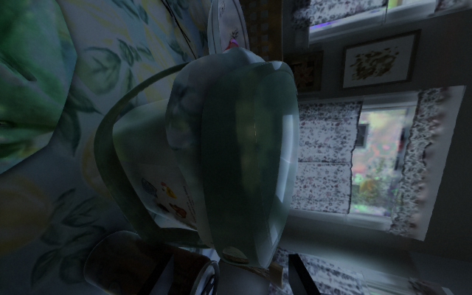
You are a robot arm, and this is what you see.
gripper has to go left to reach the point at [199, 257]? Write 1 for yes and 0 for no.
1

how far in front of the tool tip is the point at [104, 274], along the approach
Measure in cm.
3.1 cm ahead.

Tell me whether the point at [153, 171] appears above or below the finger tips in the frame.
In the frame, the point at [153, 171] is above the finger tips.

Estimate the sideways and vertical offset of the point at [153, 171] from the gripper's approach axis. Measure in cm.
Shift 7.7 cm to the left and 6.6 cm up.

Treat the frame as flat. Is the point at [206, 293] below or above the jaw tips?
In the frame, the point at [206, 293] is below the jaw tips.

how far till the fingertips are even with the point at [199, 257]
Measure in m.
0.030 m forward.

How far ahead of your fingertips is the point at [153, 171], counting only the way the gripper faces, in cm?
About 1.9 cm, forward only.

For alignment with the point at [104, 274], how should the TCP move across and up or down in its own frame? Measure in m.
To line the gripper up with the point at [104, 274] in its own frame, it should move 0.136 m to the left and 0.046 m down.

